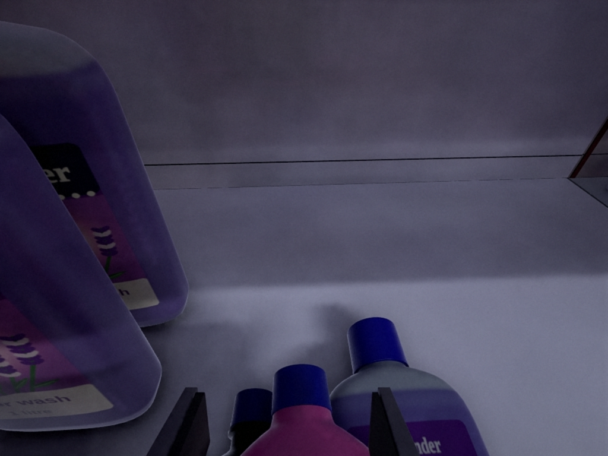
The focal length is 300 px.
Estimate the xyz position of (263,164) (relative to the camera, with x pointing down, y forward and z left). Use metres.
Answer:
(-0.089, 0.421, 0.056)

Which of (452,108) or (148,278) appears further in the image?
(452,108)

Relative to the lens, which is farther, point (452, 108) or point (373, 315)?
point (452, 108)

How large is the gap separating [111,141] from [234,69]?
22.3cm

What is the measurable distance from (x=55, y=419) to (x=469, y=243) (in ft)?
1.296

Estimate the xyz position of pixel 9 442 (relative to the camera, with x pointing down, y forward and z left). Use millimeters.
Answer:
(144, 202, 197)

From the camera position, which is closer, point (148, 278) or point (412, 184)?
point (148, 278)

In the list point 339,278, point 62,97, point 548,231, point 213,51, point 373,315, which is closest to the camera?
point 62,97

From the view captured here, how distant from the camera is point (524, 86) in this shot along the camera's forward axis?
1.215 feet

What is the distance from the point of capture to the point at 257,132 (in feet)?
1.282

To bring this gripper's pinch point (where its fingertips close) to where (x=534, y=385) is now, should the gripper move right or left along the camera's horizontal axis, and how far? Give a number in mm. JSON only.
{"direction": "right", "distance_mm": 181}

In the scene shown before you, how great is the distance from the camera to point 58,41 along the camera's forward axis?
144mm

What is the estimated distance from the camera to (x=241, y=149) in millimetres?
405

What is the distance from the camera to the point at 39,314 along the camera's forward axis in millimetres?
130

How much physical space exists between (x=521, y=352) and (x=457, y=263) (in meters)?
0.101

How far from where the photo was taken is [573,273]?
12.35 inches

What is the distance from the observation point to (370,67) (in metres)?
0.348

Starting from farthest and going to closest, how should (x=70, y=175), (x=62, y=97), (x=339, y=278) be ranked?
(x=339, y=278) > (x=70, y=175) > (x=62, y=97)

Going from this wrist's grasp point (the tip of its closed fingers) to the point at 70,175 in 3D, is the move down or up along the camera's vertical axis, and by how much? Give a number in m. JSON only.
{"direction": "up", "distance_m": 0.096}

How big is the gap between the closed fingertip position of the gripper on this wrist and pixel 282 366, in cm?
14.1

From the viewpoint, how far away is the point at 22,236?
113 mm

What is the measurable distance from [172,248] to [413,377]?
0.647 ft

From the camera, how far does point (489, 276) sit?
31.1 centimetres

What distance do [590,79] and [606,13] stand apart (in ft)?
0.231

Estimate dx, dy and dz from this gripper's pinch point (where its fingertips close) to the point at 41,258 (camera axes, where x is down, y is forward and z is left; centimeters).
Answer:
(-5.5, 1.5, 10.0)

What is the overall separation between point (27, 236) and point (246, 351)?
6.99 inches

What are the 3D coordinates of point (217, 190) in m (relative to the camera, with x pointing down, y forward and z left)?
(-0.055, 0.436, 0.125)
